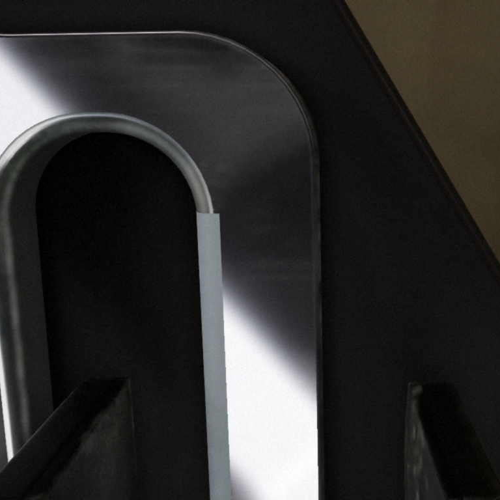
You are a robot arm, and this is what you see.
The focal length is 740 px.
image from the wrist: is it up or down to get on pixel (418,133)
up
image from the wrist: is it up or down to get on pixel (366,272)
up
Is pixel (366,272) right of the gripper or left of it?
right
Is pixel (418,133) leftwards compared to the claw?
no
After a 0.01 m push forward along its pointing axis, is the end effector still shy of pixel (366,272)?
yes
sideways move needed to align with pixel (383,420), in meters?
right 0.020 m
